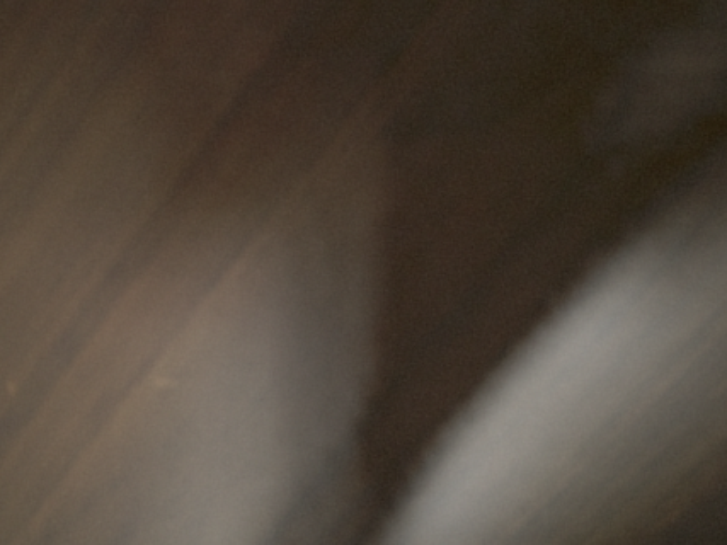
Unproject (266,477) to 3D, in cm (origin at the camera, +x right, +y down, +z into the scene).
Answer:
(-1.8, 3.7, 16.9)

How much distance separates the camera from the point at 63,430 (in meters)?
0.17

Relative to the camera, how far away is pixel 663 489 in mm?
161

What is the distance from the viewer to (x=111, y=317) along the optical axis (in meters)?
0.16

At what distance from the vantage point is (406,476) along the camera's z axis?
0.17 m

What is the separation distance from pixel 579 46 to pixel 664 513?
0.08 meters

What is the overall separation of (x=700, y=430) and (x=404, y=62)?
0.259 ft

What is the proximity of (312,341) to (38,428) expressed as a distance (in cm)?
5.5

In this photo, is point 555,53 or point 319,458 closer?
point 555,53

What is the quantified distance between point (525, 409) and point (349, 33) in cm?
6.9

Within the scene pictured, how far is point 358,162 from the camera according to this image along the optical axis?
15.1 cm

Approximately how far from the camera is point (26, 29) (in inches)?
5.95

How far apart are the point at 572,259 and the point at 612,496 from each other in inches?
1.71

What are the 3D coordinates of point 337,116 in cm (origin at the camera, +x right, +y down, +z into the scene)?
(-0.4, -2.5, 15.0)

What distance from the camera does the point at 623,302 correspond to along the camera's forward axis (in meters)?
0.15

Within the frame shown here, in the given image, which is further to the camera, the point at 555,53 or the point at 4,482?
the point at 4,482

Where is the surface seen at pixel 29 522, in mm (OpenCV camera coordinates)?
(-63, 47, 177)

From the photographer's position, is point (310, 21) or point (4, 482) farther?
point (4, 482)

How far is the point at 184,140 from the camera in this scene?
0.15 metres

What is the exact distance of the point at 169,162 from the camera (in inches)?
6.09

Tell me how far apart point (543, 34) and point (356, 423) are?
0.238 ft
